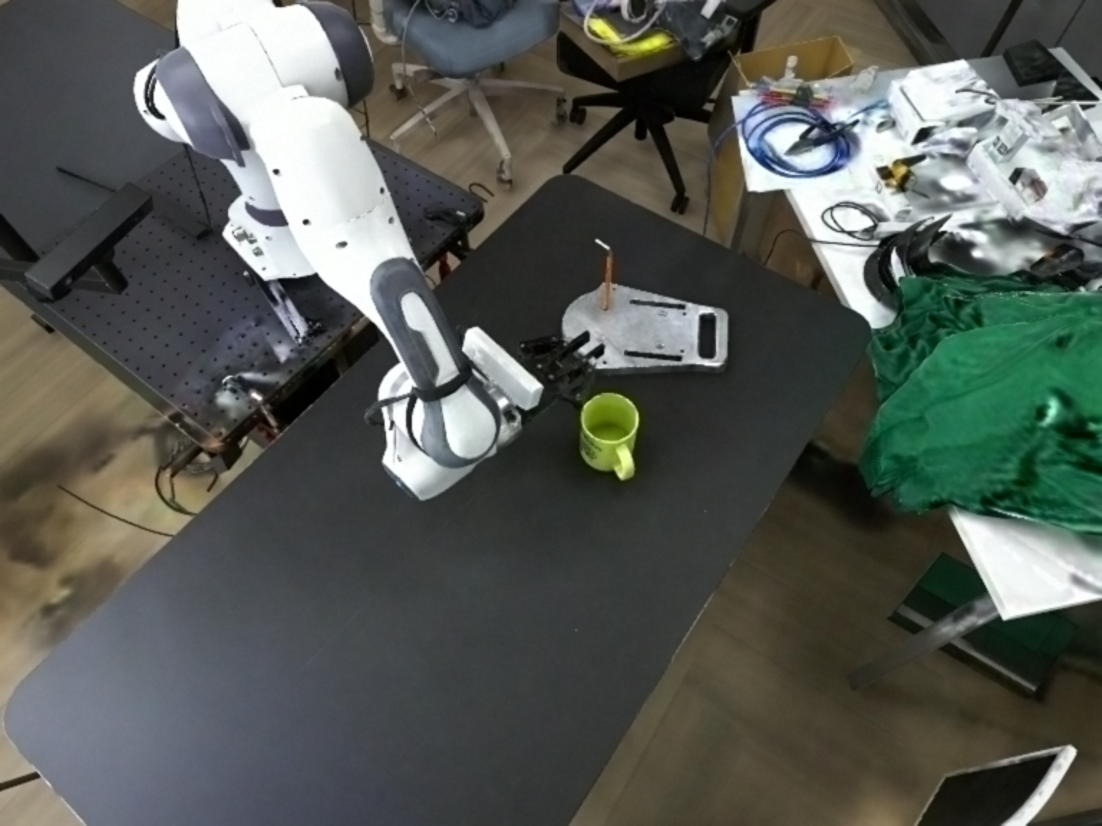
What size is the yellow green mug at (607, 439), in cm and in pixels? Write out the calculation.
Actual size ~ 12.0 cm
Opposite edges: (605, 470), (612, 393)
Apparent size = sqrt((612 - 605)**2 + (470 - 393)**2) = 77 px
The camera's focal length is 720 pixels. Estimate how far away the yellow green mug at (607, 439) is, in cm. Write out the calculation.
Depth = focal length * actual size / apparent size = 720 * 12.0 / 77 = 112.2 cm
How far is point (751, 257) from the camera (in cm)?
220.1
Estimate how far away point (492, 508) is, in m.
1.10
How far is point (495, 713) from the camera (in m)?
0.95
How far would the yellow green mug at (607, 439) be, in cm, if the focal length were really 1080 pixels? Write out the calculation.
Depth = focal length * actual size / apparent size = 1080 * 12.0 / 77 = 168.3 cm
